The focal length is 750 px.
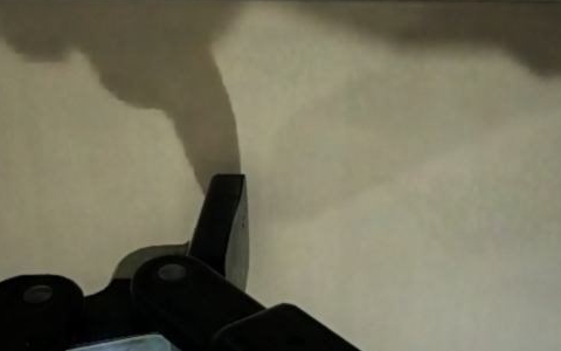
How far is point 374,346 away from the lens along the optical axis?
172 mm

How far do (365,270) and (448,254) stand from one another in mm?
19

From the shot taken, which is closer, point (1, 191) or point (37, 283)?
point (37, 283)

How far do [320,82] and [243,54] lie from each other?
17 mm

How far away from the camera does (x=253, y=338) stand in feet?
0.29

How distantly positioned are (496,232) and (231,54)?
0.222 feet

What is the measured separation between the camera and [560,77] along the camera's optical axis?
15.0 centimetres

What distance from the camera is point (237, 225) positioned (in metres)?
0.14

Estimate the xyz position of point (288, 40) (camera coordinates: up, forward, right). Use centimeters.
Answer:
(2.8, 15.5, 0.2)

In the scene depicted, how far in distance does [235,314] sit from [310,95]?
6.8cm

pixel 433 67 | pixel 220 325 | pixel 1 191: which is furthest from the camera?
pixel 1 191

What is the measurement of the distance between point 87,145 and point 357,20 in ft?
0.21

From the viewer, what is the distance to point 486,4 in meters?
0.15

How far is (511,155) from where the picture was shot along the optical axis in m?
0.15

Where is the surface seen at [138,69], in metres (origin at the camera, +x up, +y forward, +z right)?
(0.022, 0.161, -0.030)

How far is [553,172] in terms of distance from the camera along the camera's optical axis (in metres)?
0.15

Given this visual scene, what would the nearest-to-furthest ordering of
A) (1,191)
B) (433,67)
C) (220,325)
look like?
(220,325)
(433,67)
(1,191)

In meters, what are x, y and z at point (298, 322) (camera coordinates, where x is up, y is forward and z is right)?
(-0.018, 0.092, 0.002)

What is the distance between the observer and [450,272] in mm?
165

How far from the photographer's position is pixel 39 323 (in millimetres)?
101

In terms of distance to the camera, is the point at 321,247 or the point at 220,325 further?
the point at 321,247

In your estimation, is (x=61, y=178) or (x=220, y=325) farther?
(x=61, y=178)
